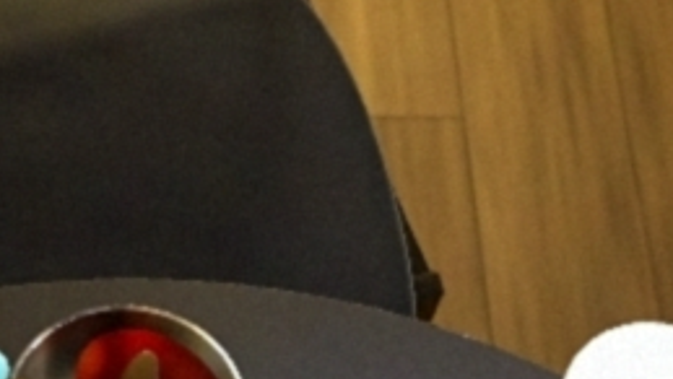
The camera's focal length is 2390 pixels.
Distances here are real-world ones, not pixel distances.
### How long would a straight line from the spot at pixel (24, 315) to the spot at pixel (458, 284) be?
It's about 1.02 metres.

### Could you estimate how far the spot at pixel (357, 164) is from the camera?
Estimated at 1.94 metres.

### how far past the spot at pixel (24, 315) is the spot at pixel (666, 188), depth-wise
The spot at pixel (666, 188) sits 1.07 metres further back.

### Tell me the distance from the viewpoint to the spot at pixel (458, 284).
Depth: 2.47 metres.

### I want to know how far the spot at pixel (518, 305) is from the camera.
It's about 2.47 metres away.

